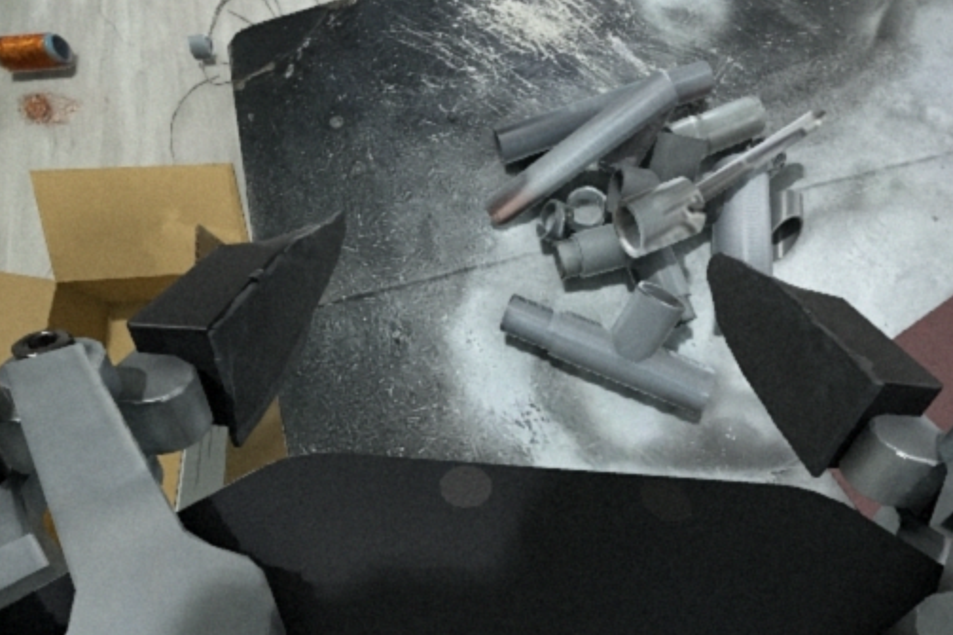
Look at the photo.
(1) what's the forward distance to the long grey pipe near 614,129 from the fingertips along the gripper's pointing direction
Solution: 0.16 meters
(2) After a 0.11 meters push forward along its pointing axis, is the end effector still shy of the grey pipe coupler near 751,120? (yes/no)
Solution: yes
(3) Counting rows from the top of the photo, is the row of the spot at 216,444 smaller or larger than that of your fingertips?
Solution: larger
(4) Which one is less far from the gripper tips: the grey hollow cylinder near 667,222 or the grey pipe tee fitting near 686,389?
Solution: the grey hollow cylinder
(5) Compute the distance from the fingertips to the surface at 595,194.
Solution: 0.18 meters
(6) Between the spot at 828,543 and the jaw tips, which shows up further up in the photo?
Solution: the jaw tips
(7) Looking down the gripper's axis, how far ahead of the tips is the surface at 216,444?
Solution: 0.15 meters
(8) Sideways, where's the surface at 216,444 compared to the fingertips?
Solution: 0.25 meters left
